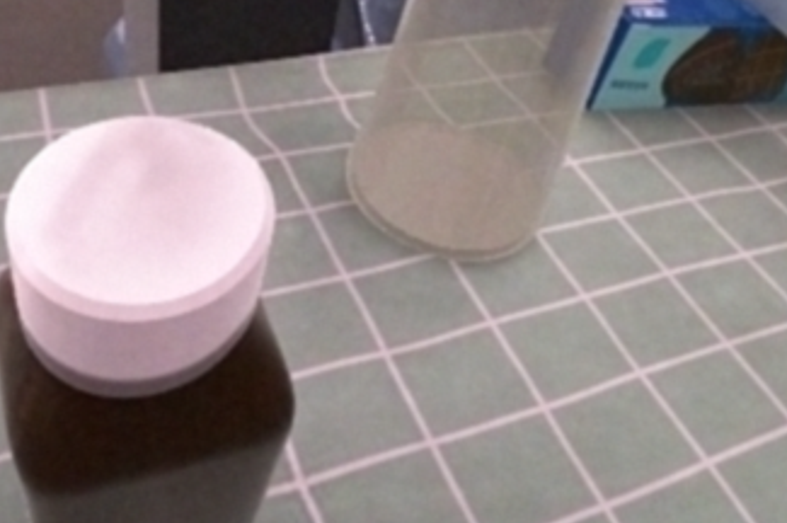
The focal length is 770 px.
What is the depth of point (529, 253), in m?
0.356
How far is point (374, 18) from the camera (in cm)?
71.8
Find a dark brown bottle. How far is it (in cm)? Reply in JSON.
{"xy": [131, 289], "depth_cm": 9.9}
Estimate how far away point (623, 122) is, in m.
0.444
